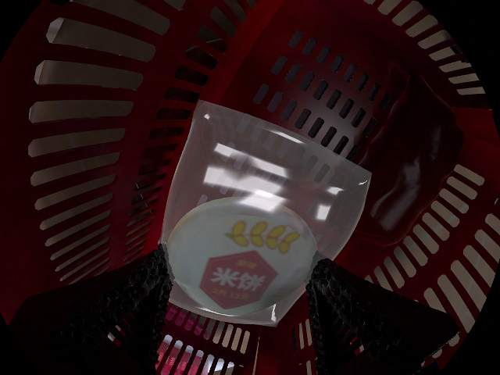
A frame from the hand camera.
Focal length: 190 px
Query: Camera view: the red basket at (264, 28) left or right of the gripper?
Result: right
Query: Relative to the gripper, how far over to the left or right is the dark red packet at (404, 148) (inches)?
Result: right by 3.7
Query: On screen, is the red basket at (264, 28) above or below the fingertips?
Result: above
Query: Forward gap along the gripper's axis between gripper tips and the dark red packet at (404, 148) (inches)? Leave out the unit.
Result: 0.5
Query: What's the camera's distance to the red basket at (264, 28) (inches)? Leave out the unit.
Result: 4.2
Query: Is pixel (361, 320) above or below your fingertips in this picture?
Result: below
